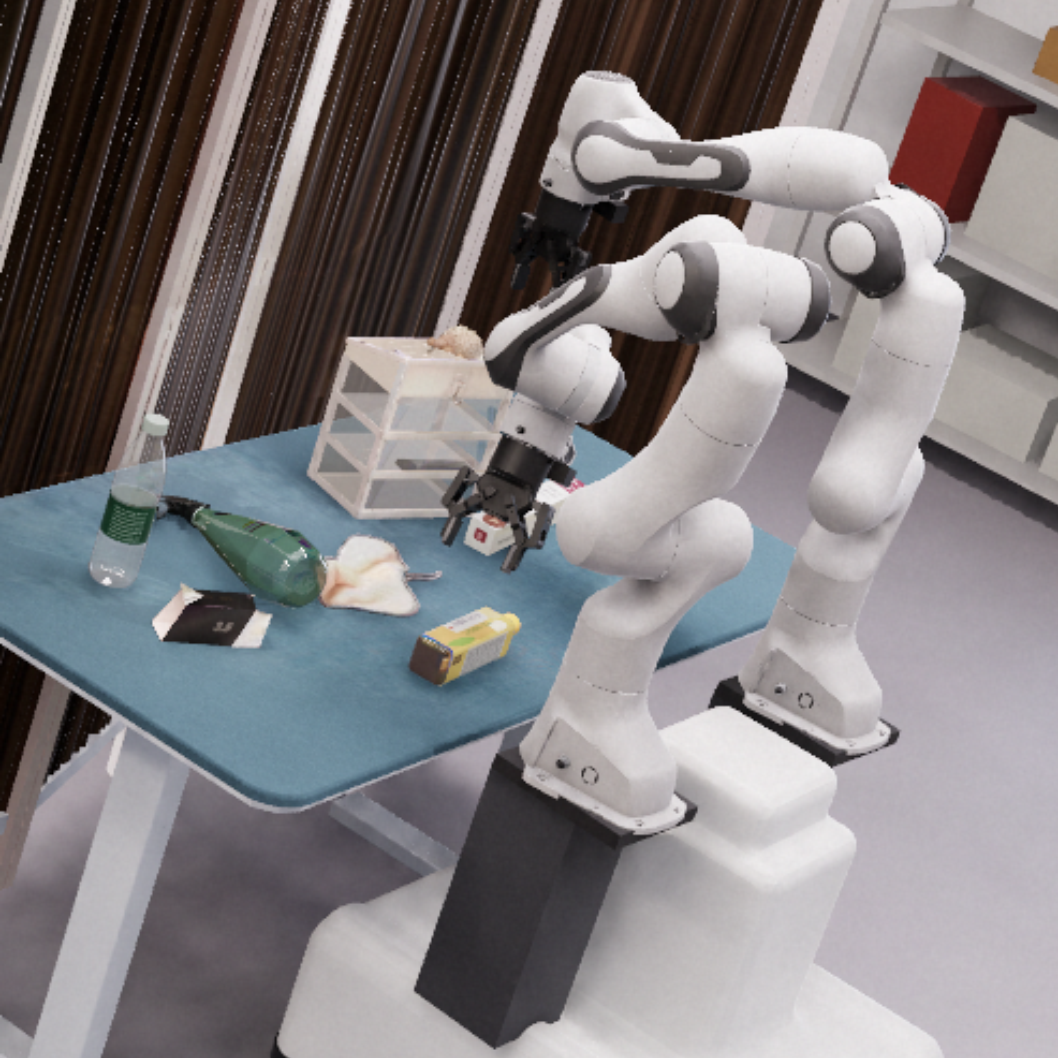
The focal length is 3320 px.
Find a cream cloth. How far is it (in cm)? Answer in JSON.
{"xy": [376, 580], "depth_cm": 447.0}
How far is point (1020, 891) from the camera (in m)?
5.948
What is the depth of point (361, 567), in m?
4.513
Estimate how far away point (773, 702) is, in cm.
449.4
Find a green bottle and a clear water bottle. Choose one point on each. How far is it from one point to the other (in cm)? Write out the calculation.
Green bottle: pixel (286, 580), depth ≈ 425.3 cm
Clear water bottle: pixel (136, 494), depth ≈ 416.1 cm
Gap across the image ≈ 20.8 cm
Depth gap = 425.3 − 416.1 = 9.2 cm
Straight-line distance = √(gap across the image² + depth gap²) = √(20.8² + 9.2²) = 22.7 cm
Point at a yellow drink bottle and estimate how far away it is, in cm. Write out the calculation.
Position in the image: (479, 627)
Edges: (450, 622), (472, 669)
Size in the image = √((472 − 450)² + (669 − 622)²) = 52 px
Physical size ≈ 6.7 cm
Depth = focal length × physical size ÷ size in the image = 3320 × 6.7 ÷ 52 = 427.8 cm
